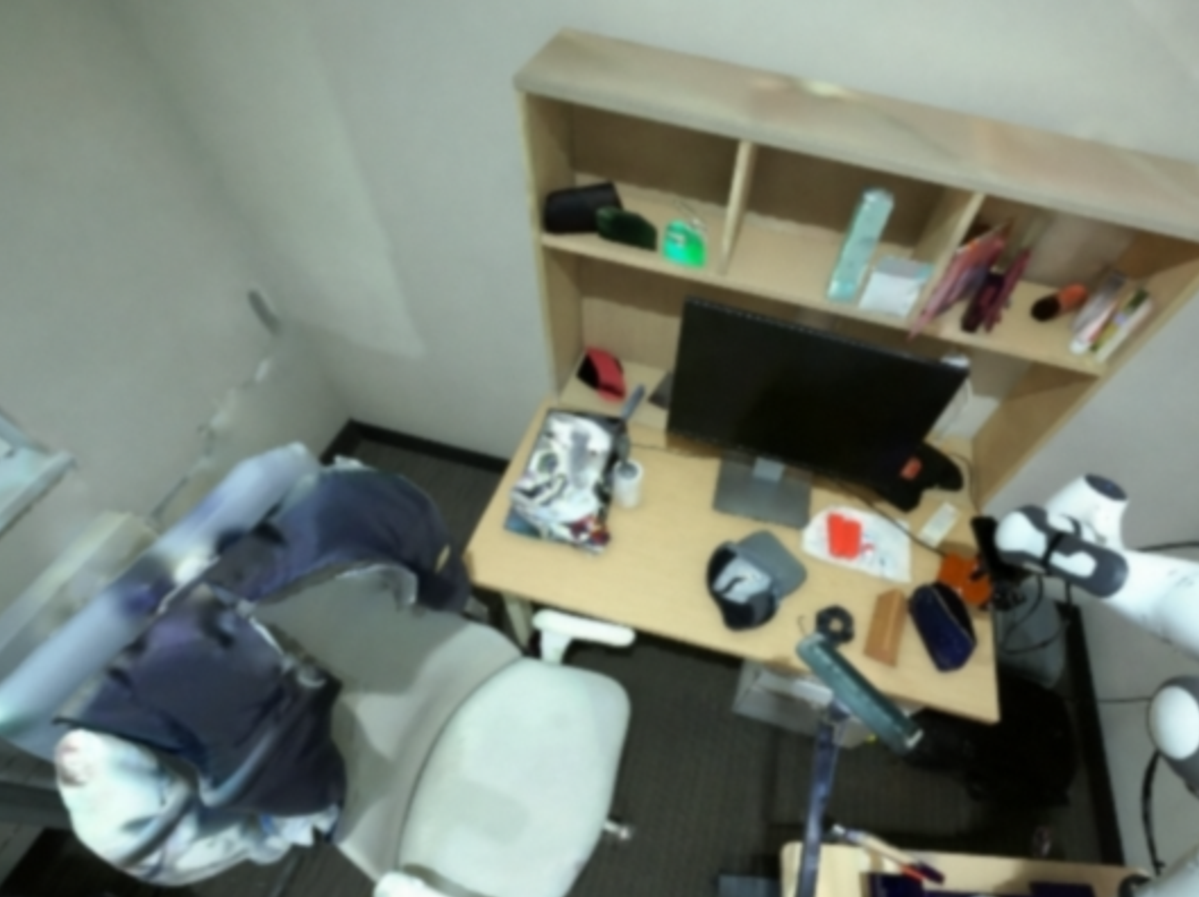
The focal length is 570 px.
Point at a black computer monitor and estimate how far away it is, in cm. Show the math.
Location: (794, 420)
Edges: (671, 395), (911, 457)
Size in pixels = √((911 - 671)² + (457 - 395)²) = 248 px
Real size ≈ 52.8 cm
Distance = focal length · real size / size in pixels = 570 · 52.8 / 248 = 121.4 cm
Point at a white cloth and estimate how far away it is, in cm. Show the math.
Location: (817, 547)
Edges: (807, 527), (908, 553)
Size in pixels = √((908 - 807)² + (553 - 527)²) = 104 px
Real size ≈ 25.8 cm
Distance = focal length · real size / size in pixels = 570 · 25.8 / 104 = 141.4 cm
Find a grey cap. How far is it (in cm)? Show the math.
Location: (744, 590)
Edges: (716, 547), (778, 609)
Size in pixels = √((778 - 716)² + (609 - 547)²) = 88 px
Real size ≈ 19.6 cm
Distance = focal length · real size / size in pixels = 570 · 19.6 / 88 = 127.0 cm
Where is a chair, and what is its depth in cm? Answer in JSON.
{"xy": [461, 832], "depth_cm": 124.7}
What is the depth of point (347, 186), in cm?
145.1
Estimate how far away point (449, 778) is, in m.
1.30
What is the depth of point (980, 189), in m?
0.90
